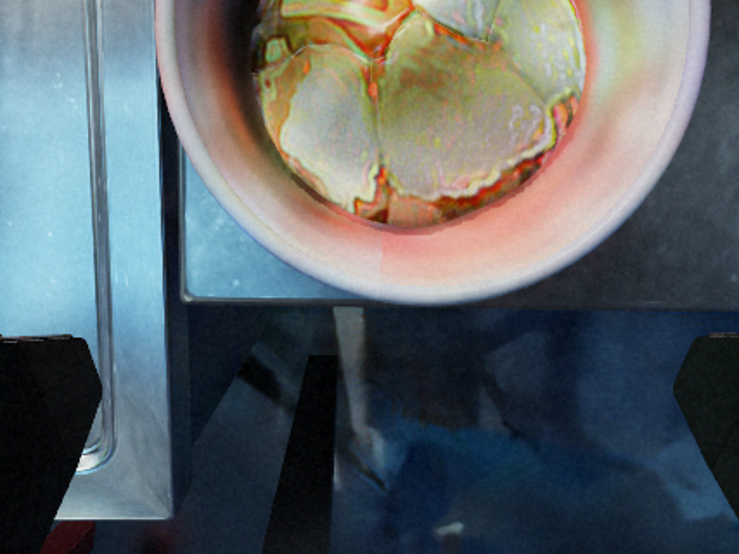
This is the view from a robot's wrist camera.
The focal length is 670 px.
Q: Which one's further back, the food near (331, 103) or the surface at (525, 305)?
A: the surface at (525, 305)
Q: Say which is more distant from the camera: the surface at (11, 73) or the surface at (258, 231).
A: the surface at (11, 73)
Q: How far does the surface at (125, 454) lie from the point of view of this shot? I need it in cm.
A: 41.6 centimetres
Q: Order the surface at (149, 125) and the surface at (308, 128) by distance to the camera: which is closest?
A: the surface at (308, 128)
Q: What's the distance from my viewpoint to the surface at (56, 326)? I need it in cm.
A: 41.3 centimetres
